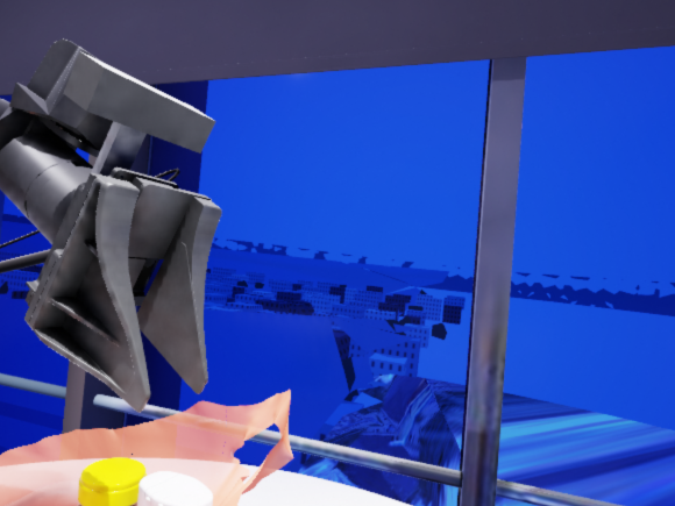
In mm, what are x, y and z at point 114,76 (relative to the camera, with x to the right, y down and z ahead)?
(-121, -95, 239)

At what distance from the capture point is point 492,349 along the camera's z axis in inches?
36.39

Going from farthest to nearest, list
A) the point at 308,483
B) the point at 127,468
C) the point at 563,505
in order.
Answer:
the point at 563,505 > the point at 308,483 > the point at 127,468

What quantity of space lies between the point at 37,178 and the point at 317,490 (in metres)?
0.43

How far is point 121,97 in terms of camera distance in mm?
249

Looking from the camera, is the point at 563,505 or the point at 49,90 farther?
the point at 563,505

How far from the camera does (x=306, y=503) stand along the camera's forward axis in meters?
0.48

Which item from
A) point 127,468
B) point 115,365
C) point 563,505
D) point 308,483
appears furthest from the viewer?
point 563,505

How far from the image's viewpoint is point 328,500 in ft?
1.61

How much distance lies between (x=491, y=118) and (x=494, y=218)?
20.5 centimetres

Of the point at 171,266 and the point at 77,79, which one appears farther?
the point at 171,266

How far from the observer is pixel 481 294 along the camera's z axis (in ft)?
3.08

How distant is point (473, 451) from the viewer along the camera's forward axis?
3.016ft

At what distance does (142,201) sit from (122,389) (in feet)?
0.35

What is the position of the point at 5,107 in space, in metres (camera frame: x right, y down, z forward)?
(-0.245, -0.107, 0.320)

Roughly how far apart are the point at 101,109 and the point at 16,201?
4.34 inches

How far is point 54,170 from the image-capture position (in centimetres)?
28.6

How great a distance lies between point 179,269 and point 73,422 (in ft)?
3.80

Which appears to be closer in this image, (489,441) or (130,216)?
(130,216)

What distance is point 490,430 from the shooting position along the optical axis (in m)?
0.91

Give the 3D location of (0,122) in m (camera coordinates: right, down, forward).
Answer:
(-0.231, -0.089, 0.298)

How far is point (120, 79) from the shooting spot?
0.24m

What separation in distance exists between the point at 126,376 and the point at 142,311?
78mm
